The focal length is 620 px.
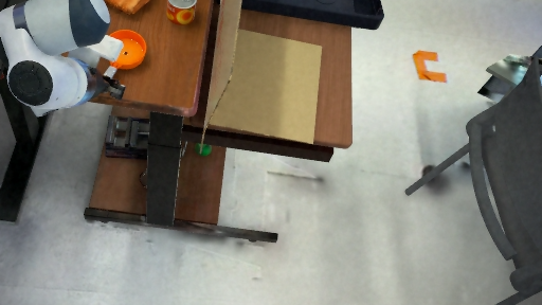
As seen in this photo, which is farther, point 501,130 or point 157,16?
point 501,130

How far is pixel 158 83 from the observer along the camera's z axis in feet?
4.439

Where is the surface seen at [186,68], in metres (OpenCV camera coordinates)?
(-0.187, -0.187, 1.387)

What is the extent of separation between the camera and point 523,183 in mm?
1555

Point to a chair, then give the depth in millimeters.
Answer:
(519,181), 1571 millimeters

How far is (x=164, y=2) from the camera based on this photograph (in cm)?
147.4

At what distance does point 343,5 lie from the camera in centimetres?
168.0

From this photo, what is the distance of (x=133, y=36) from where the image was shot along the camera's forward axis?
137.7 cm

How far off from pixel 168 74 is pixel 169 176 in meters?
0.377

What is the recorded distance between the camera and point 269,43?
162.7cm

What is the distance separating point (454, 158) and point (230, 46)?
995mm

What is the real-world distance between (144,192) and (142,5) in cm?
72.5

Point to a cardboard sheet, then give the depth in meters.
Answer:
(275,75), 1.577 meters

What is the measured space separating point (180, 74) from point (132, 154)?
733 mm

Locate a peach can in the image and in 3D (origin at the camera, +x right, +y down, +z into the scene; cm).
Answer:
(176, 19), at (-21.7, -30.5, 143.2)

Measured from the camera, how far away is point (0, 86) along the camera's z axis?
1.726 meters

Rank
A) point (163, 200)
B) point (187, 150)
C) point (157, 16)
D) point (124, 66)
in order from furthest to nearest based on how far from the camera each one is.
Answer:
point (187, 150) → point (163, 200) → point (157, 16) → point (124, 66)

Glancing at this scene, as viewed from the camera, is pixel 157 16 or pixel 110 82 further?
pixel 157 16

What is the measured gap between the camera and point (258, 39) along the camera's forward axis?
162.8 centimetres

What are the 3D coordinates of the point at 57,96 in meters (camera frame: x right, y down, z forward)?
(-0.338, -0.088, 0.989)
